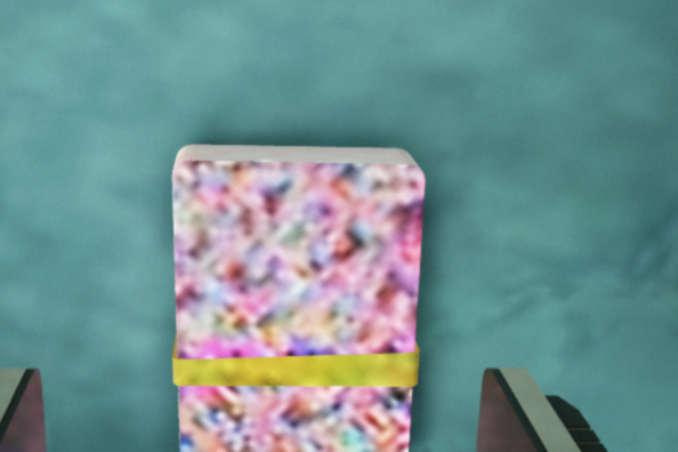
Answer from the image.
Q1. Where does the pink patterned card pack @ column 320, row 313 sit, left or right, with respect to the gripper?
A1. The answer is right.

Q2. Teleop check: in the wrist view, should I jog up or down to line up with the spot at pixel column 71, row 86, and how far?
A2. 5.1 cm up relative to the gripper axis.

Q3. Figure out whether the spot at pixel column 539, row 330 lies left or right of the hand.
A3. It's right for the spot at pixel column 539, row 330.

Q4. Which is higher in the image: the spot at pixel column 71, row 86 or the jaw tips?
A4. The spot at pixel column 71, row 86 is higher in the image.

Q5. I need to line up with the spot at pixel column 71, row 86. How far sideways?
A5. Should be 4.3 cm to the left.

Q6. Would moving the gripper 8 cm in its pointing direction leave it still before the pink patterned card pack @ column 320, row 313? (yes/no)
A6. No

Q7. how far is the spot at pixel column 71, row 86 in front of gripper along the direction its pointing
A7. The spot at pixel column 71, row 86: 5.5 cm.

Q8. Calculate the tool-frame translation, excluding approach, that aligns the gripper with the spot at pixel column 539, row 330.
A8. Move 7.2 cm to the right and 1.2 cm down.

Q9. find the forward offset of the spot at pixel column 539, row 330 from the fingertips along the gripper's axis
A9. 5.5 cm or so.

